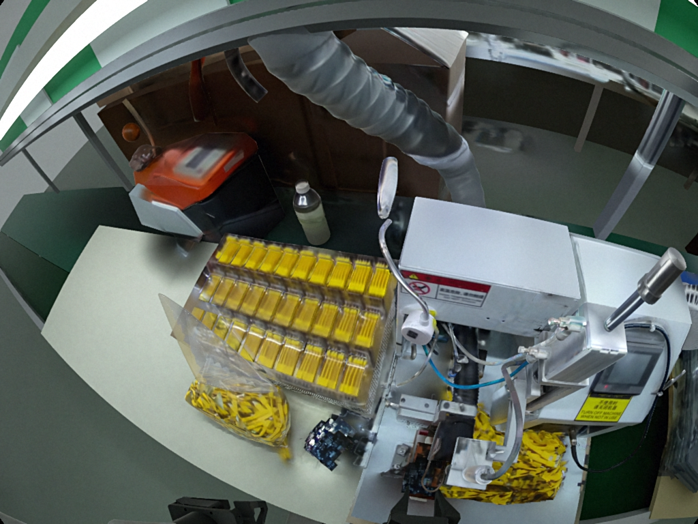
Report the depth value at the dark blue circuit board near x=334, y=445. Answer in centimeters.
41.6
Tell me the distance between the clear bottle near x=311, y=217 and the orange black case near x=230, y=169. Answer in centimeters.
22.3
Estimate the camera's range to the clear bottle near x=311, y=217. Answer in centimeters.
67.5
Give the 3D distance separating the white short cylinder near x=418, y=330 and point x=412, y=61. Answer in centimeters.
53.2
